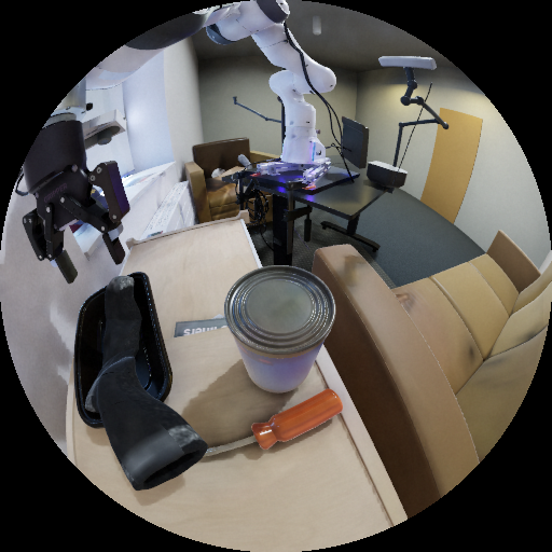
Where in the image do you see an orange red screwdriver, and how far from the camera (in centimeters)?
(307, 414), 13.7 centimeters

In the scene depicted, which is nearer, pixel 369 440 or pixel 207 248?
pixel 369 440

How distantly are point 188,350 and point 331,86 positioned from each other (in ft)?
2.569

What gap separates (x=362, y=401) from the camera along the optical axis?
288 millimetres

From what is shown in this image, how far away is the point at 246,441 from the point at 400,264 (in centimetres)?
177.3

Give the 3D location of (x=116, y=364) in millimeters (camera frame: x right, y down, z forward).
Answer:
(-156, 87, 126)

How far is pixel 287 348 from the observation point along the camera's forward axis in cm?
10.4

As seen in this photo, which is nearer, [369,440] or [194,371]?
[369,440]

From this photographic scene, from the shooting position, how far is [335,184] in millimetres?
642

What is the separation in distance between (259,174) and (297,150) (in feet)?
0.593

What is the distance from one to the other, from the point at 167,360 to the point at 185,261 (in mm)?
279

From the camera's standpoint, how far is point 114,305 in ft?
0.689

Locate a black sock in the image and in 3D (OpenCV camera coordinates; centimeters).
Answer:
(121, 403), at (-11.0, 9.1, 8.1)

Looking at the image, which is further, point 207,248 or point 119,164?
point 119,164

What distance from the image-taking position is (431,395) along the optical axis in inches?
6.89

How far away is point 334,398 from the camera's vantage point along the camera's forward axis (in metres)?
0.147

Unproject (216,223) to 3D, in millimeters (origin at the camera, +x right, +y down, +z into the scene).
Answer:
(-169, -148, 508)

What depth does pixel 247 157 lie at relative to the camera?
169.3 cm

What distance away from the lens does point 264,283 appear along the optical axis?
141mm
